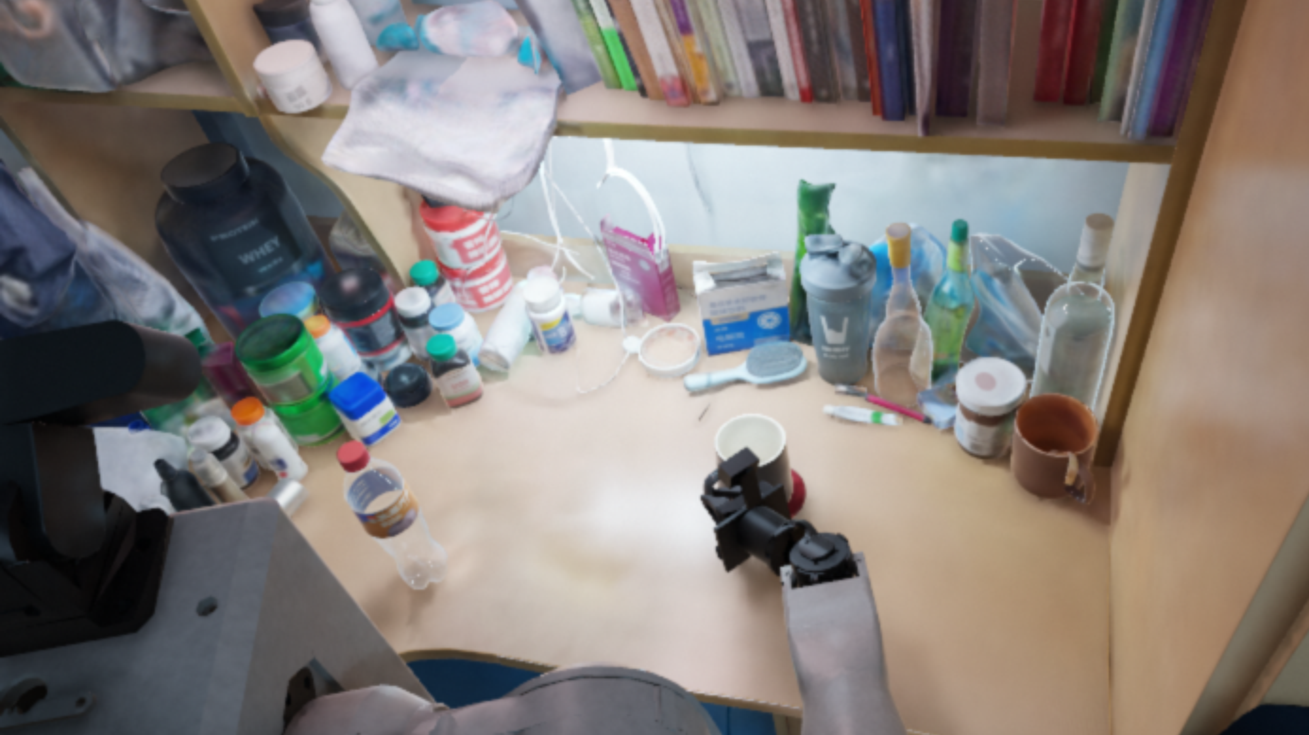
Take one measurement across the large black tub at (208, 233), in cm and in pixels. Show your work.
Actual span ~ 19.5 cm
Edge pixels: (175, 264), (296, 199)
Span in the image = sqrt((296 - 175)**2 + (264 - 199)**2) = 137 px
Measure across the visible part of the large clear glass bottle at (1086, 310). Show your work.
Actual span ~ 7.7 cm
Edge pixels: (1048, 302), (1114, 316)
Span in the image = sqrt((1114 - 1048)**2 + (316 - 302)**2) = 67 px
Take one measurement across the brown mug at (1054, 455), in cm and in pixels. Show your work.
Actual span ~ 12.9 cm
Edge pixels: (1050, 498), (1060, 395)
Span in the image = sqrt((1060 - 1050)**2 + (498 - 395)**2) = 103 px
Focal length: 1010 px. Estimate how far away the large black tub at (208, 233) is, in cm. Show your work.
Distance from the camera = focal length * actual span / span in the image = 1010 * 19.5 / 137 = 143.8 cm
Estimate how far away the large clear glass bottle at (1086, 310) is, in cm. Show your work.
Distance from the camera = focal length * actual span / span in the image = 1010 * 7.7 / 67 = 116.1 cm
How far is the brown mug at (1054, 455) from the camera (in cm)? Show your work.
Distance from the camera = focal length * actual span / span in the image = 1010 * 12.9 / 103 = 126.5 cm
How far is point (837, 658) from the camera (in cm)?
95.7
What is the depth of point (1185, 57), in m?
0.89
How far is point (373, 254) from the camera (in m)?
1.54
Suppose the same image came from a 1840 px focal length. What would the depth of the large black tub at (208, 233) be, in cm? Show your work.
Distance from the camera = focal length * actual span / span in the image = 1840 * 19.5 / 137 = 261.9 cm
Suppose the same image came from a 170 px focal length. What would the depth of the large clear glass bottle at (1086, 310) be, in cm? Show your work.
Distance from the camera = focal length * actual span / span in the image = 170 * 7.7 / 67 = 19.5 cm
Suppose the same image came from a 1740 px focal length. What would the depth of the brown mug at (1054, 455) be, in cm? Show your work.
Distance from the camera = focal length * actual span / span in the image = 1740 * 12.9 / 103 = 217.9 cm
